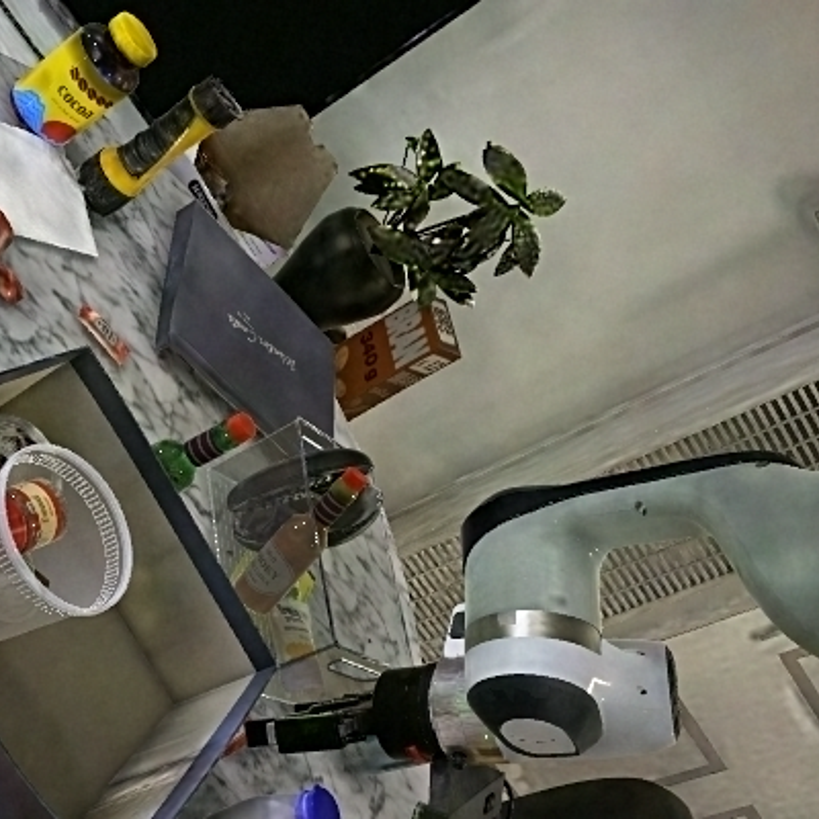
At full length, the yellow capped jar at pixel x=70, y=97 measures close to 0.14 meters.
